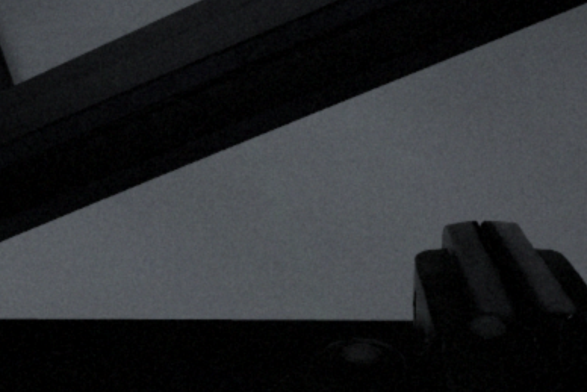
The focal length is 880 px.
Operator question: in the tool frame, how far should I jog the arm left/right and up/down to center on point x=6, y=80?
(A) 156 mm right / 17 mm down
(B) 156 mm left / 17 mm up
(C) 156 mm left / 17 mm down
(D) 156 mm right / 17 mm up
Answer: C
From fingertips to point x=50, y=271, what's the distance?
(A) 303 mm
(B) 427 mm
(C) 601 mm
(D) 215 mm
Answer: A
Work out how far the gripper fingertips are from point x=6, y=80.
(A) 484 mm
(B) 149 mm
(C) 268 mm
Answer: C
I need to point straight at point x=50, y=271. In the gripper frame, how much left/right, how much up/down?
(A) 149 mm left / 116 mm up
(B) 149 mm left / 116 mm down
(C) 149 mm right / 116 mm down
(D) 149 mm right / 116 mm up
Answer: B
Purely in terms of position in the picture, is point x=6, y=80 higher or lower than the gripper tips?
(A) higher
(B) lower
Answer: A
